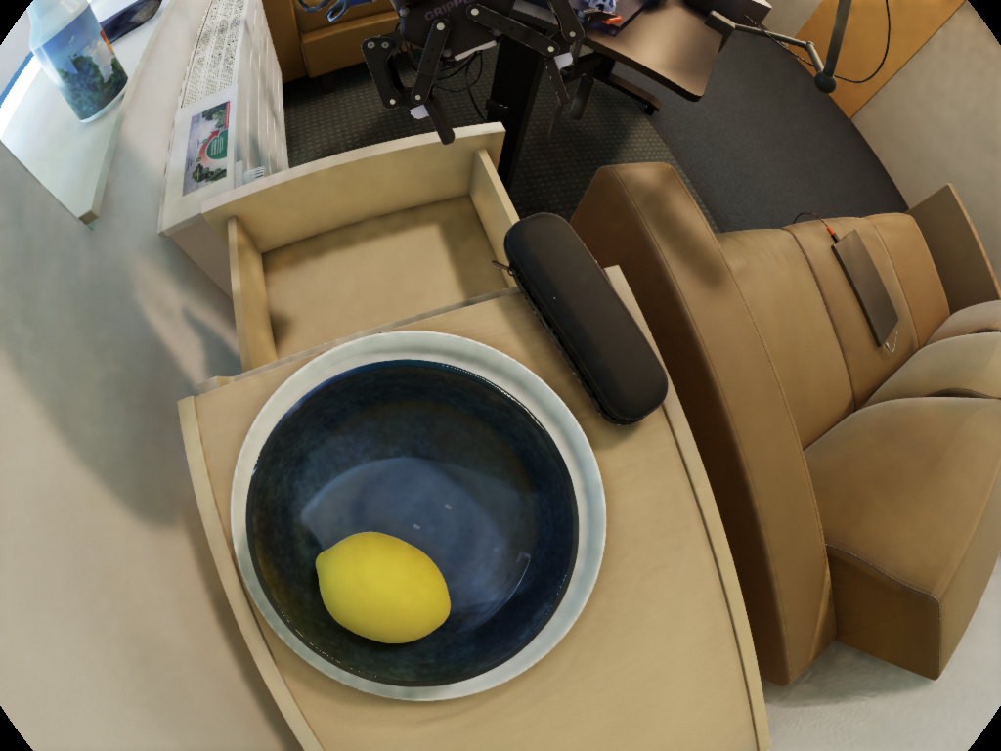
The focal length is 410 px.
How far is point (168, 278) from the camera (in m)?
0.438
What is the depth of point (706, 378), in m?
0.392
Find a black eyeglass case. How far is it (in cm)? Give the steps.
Position in the image: (599, 357)
Edges: (516, 222), (651, 412)
Span in the image = sqrt((651 - 516)^2 + (412 - 222)^2) = 233 px
Physical span: about 17.6 cm
Distance from the camera = focal length * physical span / span in the image = 410 * 17.6 / 233 = 31.0 cm
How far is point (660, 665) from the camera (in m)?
0.268
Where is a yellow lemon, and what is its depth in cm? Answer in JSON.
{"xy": [369, 602], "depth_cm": 18.3}
